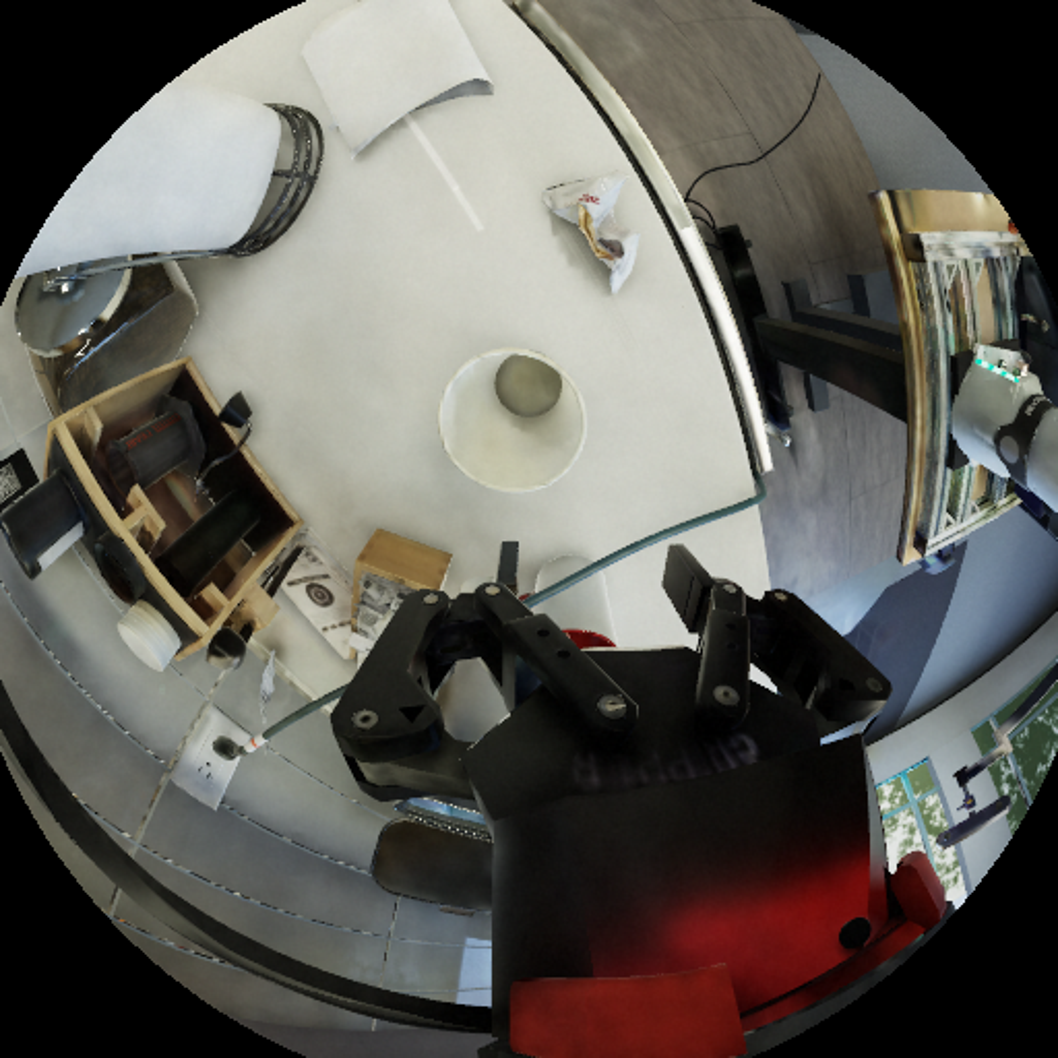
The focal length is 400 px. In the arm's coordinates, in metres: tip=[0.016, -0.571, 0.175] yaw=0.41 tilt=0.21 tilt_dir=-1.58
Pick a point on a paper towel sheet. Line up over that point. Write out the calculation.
Paper towel sheet: at (354, 120)
Where the gripper would land: (577, 421)
Error right in the image ≈ -0.196 m
Error up in the image ≈ 0.286 m
Image right, in the arm's axes = (cos(yaw), sin(yaw)) = (cos(0.41), sin(0.41)) = (0.917, 0.399)
Image up, in the arm's axes = (-sin(yaw), cos(yaw)) = (-0.399, 0.917)
Move = error right · image right + error up · image up = -0.196 · (0.917, 0.399) + 0.286 · (-0.399, 0.917) = (-0.294, 0.184) m
Goal = tip + move = (0.016, -0.571) + (-0.294, 0.184) = (-0.278, -0.387) m
Length of the move = √((-0.294)² + 0.184²) = 0.347 m
Lined up before the move (within 0.02 m)? 0.347 ≥ 0.02, so no
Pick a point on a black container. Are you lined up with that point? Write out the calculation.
Black container: at (81, 511)
Where the gripper would land: (577, 421)
Error right in the image ≈ -0.425 m
Error up in the image ≈ 0.001 m
Image right, in the arm's axes = (cos(yaw), sin(yaw)) = (cos(0.41), sin(0.41)) = (0.917, 0.399)
Image up, in the arm's axes = (-sin(yaw), cos(yaw)) = (-0.399, 0.917)
Move = error right · image right + error up · image up = -0.425 · (0.917, 0.399) + 0.001 · (-0.399, 0.917) = (-0.390, -0.169) m
Goal = tip + move = (0.016, -0.571) + (-0.390, -0.169) = (-0.374, -0.740) m
Length of the move = √((-0.390)² + (-0.169)²) = 0.425 m
Lined up (within 0.02 m)? 0.425 ≥ 0.02, so no
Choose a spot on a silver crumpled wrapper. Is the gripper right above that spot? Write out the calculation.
Silver crumpled wrapper: at (589, 211)
Where the gripper would land: (577, 421)
Error right in the image ≈ -0.003 m
Error up in the image ≈ 0.172 m
Image right, in the arm's axes = (cos(yaw), sin(yaw)) = (cos(0.41), sin(0.41)) = (0.917, 0.399)
Image up, in the arm's axes = (-sin(yaw), cos(yaw)) = (-0.399, 0.917)
Move = error right · image right + error up · image up = -0.003 · (0.917, 0.399) + 0.172 · (-0.399, 0.917) = (-0.071, 0.157) m
Goal = tip + move = (0.016, -0.571) + (-0.071, 0.157) = (-0.055, -0.414) m
Length of the move = √((-0.071)² + 0.157²) = 0.172 m
Lined up (within 0.02 m)? 0.172 ≥ 0.02, so no
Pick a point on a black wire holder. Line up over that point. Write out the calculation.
Black wire holder: at (234, 249)
Where the gripper would land: (577, 421)
Error right in the image ≈ -0.312 m
Error up in the image ≈ 0.185 m
Image right, in the arm's axes = (cos(yaw), sin(yaw)) = (cos(0.41), sin(0.41)) = (0.917, 0.399)
Image up, in the arm's axes = (-sin(yaw), cos(yaw)) = (-0.399, 0.917)
Move = error right · image right + error up · image up = -0.312 · (0.917, 0.399) + 0.185 · (-0.399, 0.917) = (-0.360, 0.045) m
Goal = tip + move = (0.016, -0.571) + (-0.360, 0.045) = (-0.344, -0.526) m
Length of the move = √((-0.360)² + 0.045²) = 0.363 m
Lined up before the move (within 0.02 m)? 0.363 ≥ 0.02, so no
